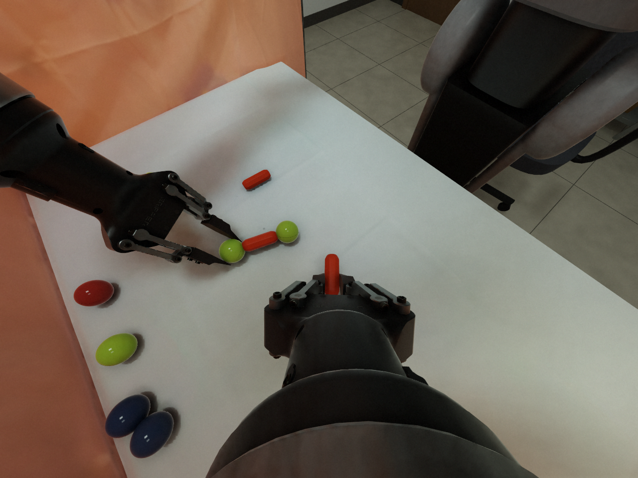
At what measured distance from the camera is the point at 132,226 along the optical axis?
17.3cm

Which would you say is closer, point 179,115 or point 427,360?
point 427,360

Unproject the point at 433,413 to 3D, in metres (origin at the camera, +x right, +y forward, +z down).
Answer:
(0.019, 0.031, 0.030)

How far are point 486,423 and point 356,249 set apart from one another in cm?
24.8

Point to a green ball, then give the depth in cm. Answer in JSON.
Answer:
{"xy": [108, 354], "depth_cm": 21.0}

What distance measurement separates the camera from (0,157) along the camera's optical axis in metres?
0.11

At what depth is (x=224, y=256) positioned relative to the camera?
0.26 m

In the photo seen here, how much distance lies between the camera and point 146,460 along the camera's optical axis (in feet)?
0.66

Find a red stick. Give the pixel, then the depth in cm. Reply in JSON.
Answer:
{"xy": [261, 240], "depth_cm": 26.8}

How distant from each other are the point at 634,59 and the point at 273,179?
1.554ft

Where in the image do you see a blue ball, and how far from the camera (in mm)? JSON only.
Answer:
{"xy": [149, 434], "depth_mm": 185}

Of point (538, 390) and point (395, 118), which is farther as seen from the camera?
point (395, 118)

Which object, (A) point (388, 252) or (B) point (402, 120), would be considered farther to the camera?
(B) point (402, 120)

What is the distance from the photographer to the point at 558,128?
25.9 cm

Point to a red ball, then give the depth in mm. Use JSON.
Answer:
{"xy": [83, 294], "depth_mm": 234}

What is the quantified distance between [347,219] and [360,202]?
41mm

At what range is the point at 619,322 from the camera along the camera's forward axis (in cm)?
25.2

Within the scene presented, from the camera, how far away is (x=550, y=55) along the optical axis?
0.23 m

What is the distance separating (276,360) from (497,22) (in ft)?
2.02

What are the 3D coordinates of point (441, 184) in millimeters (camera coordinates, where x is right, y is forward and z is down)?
(223, 338, -99)

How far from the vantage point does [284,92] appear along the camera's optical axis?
0.44m
